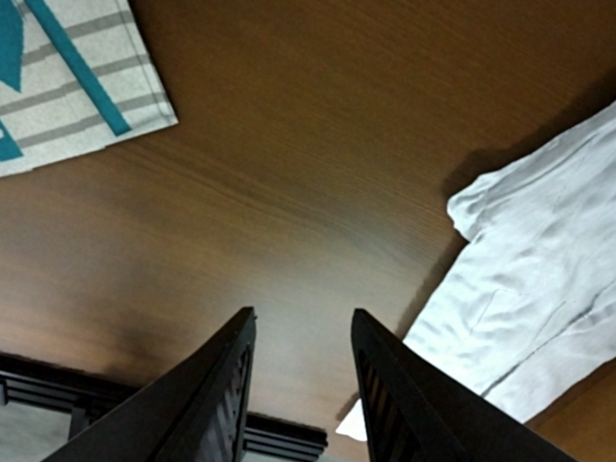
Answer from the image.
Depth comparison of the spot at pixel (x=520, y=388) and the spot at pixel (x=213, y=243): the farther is the spot at pixel (x=520, y=388).
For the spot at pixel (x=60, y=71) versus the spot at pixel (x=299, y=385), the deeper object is the spot at pixel (x=299, y=385).
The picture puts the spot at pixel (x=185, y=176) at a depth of 22.2 cm.
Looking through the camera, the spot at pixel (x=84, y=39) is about 17.2 cm away.
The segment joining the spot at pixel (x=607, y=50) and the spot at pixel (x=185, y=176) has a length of 37.8 cm.
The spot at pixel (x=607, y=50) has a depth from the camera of 20.2 cm.
